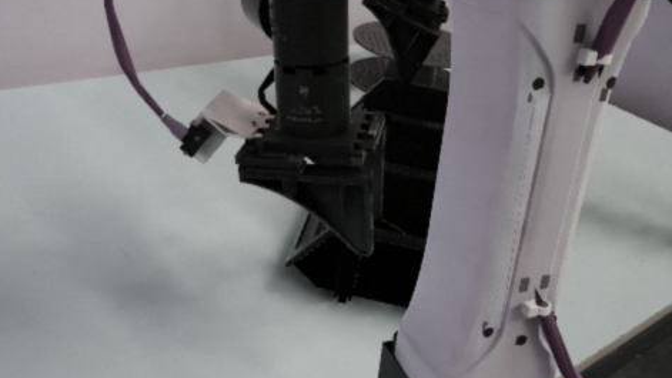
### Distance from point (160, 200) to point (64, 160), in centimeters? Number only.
13.1

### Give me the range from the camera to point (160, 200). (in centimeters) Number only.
72.2

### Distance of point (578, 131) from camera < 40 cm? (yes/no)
Yes

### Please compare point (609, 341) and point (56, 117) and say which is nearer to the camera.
point (609, 341)

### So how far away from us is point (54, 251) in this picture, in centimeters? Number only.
62.6

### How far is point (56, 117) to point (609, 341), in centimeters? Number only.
66.8

